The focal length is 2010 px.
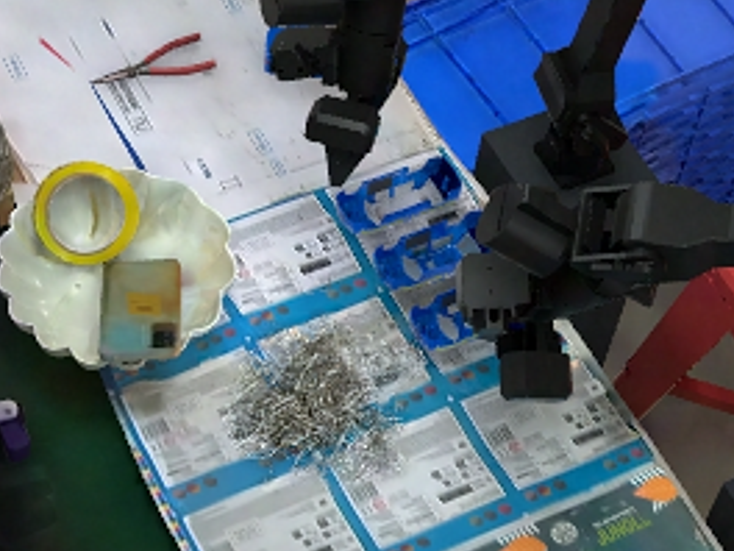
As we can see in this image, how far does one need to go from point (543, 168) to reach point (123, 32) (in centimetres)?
47.2

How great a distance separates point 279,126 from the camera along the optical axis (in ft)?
6.847

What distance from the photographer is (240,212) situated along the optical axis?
2018 millimetres

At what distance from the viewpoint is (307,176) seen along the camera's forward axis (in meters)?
2.053

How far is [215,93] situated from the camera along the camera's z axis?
2105mm

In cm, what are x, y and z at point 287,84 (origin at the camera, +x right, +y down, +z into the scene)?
(-8.4, -20.2, 212.2)

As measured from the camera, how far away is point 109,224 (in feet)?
6.483

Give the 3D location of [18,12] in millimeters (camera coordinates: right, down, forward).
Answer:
(-376, -283, 2144)

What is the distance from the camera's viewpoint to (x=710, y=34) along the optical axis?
2.610 m

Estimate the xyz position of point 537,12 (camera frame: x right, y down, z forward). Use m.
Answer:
(0.221, -0.340, 2.593)

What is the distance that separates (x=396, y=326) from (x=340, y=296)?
64 millimetres

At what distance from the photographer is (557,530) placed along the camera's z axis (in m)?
1.842

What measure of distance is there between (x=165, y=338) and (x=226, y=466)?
5.17 inches

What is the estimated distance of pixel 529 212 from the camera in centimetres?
159.4

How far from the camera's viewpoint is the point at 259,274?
1971 mm
